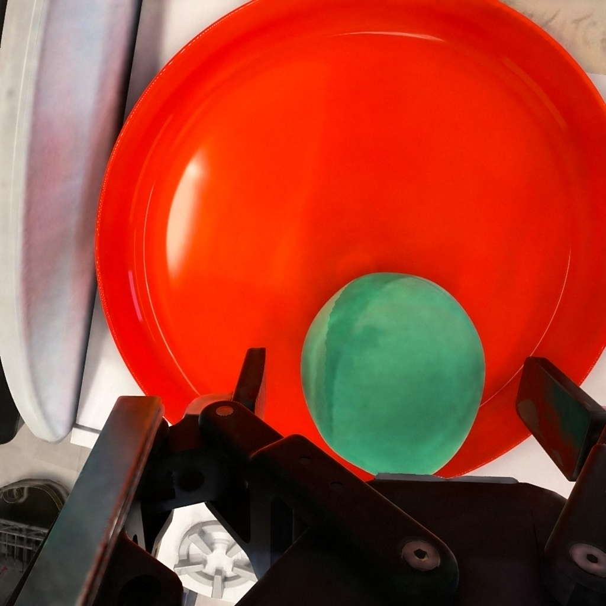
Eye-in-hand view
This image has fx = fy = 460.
Looking at the gripper, is the spot at pixel <285, 119> off to its left or its right? left
Is the spot at pixel <278, 252> on the left or right of the gripper as seen in the photo? left
How far away along the pointing direction is the spot at pixel <285, 119> from the gripper fingertips, in centimetres? Number only. 1.5
Sideways, where's the spot at pixel <354, 163> compared to the fingertips, in centimetres? Number only. Count right as positive. -1.3
In the end effector frame, what up/down move lines me up with the spot at pixel <285, 119>, in centimetres? Number only. Positive means down. -8.4
